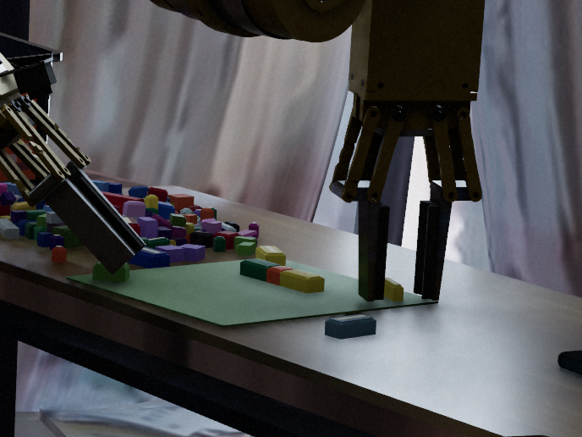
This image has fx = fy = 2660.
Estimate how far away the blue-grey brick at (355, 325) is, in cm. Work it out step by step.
Actual span ~ 3.6 cm
Edges: (325, 330), (376, 323)
Span in pixels = sqrt((376 - 325)**2 + (330 - 323)**2) = 51 px
Distance from the camera = focal length * actual span / span in pixels = 2660 * 3.6 / 51 = 187.8 cm
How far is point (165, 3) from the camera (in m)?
1.636
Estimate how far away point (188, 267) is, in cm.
198.6
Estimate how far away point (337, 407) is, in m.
1.655
